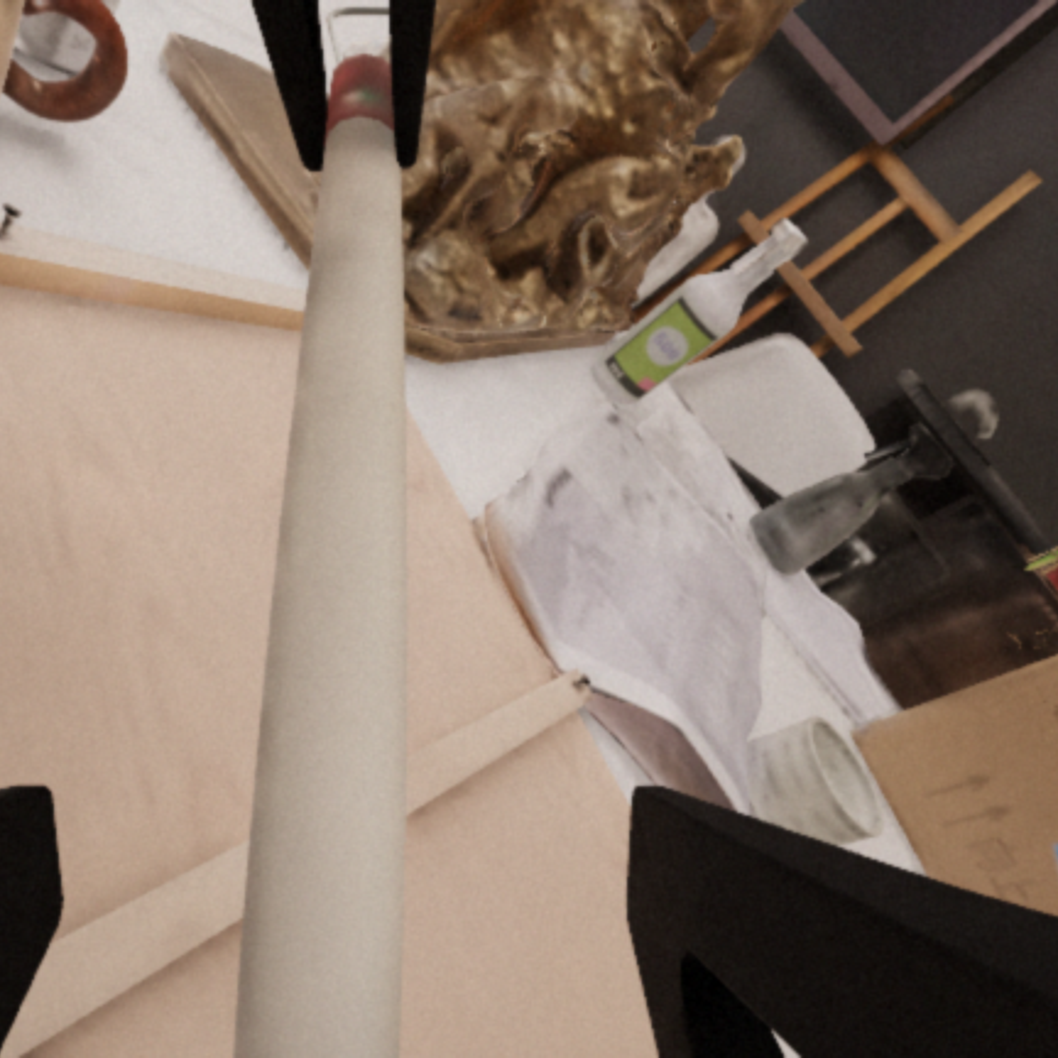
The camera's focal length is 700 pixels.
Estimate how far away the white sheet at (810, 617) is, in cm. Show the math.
Physical span ≈ 21.9 cm
Edges: (766, 564), (888, 710)
Span in the image = √((888 - 766)² + (710 - 564)²) = 190 px
Distance from the camera = focal length · physical span / span in the image = 700 · 21.9 / 190 = 80.7 cm
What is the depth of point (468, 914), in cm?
28.8
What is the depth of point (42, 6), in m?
0.32
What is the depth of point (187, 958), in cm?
21.4
